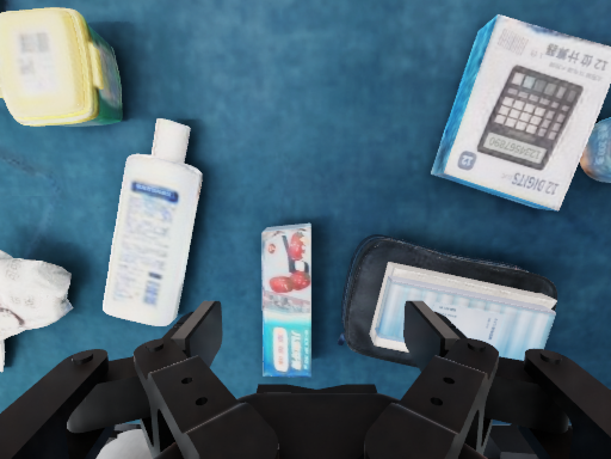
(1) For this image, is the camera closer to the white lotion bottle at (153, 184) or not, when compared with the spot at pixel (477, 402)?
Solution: nope
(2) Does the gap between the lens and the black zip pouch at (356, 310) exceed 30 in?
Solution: nope
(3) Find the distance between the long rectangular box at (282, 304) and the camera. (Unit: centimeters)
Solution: It's 30.5 cm away.
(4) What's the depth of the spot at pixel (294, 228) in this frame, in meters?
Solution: It's roughly 0.294 m from the lens.
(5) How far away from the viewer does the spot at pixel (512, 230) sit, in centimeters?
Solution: Somewhere near 32.7 cm.
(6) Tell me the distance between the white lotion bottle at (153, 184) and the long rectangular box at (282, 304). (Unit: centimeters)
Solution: It comes to 17.2 cm.
